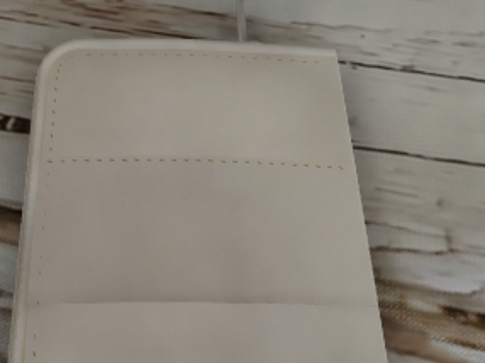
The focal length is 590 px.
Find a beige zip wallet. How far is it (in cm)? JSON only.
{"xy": [212, 150], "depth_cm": 15.4}
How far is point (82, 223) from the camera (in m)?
0.14
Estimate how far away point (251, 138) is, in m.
0.16
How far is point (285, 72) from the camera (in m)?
0.17
